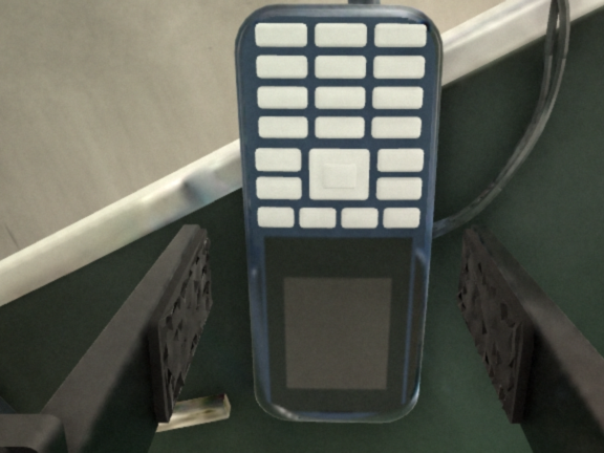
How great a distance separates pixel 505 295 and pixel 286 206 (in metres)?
0.061

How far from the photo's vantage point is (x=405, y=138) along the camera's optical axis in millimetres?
154

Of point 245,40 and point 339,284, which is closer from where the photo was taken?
point 245,40

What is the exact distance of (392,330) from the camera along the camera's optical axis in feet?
0.573

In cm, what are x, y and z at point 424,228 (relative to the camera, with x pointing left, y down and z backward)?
(-3.2, 0.0, -16.2)

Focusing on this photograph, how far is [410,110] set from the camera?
151 mm

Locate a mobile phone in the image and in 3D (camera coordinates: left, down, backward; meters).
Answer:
(324,317), at (-0.006, 0.025, -0.173)

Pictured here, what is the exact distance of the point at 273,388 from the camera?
0.185 meters

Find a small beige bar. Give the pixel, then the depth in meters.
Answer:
(218, 409), 0.204 meters

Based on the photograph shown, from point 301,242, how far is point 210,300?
0.028 meters

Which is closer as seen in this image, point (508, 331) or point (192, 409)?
point (508, 331)

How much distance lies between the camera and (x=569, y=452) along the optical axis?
0.096 meters

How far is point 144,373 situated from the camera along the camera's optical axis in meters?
0.114

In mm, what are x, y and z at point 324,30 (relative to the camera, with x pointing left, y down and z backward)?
(-5, -45, -144)

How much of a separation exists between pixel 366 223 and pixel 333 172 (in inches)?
0.64

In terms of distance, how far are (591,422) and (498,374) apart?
40mm

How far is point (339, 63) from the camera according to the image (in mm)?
146

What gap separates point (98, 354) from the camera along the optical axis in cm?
10.4

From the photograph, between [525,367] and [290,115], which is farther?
[290,115]
